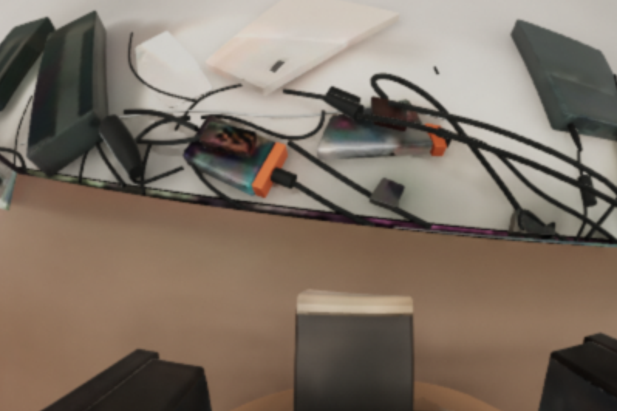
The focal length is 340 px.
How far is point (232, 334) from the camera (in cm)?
22.0
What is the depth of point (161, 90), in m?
0.345
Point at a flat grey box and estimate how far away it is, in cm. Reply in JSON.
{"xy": [576, 87], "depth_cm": 31.8}
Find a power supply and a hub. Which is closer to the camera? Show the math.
Power supply: pixel (11, 56), depth ≈ 35.3 cm
Hub: pixel (242, 150), depth ≈ 27.1 cm
Compare the depths: 27.1 < 35.3
Closer to the camera: hub
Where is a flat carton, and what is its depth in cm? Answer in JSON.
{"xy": [285, 45], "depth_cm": 35.9}
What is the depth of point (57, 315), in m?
0.214
